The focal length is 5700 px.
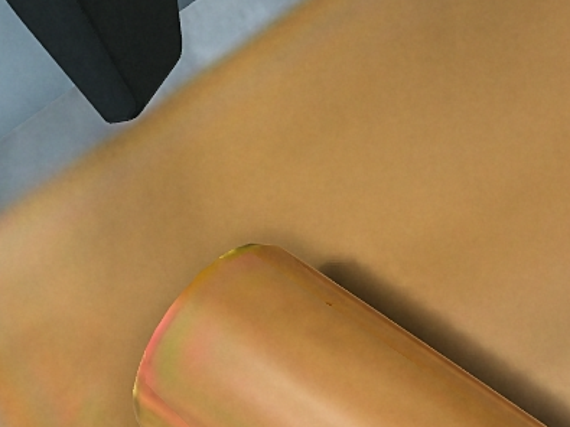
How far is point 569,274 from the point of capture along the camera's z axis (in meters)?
0.650

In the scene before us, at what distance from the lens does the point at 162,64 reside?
0.563 metres

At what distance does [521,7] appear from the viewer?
26.08 inches

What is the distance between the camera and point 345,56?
2.191 feet

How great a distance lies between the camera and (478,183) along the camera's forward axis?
0.657 m

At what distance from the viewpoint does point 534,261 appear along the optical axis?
2.140ft

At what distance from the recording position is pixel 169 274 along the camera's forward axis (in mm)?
667

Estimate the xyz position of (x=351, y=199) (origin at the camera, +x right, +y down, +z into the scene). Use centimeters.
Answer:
(0.8, -0.2, 66.2)

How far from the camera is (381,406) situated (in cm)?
62.6

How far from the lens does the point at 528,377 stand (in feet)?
2.127
